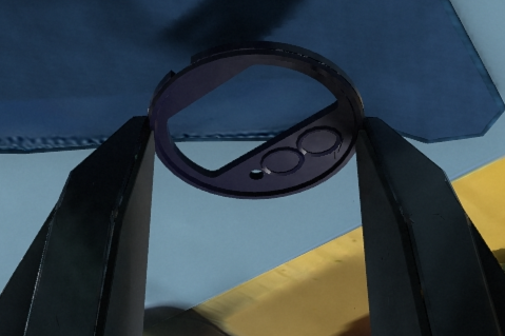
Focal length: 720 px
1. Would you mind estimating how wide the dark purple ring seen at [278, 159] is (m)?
approx. 0.03 m
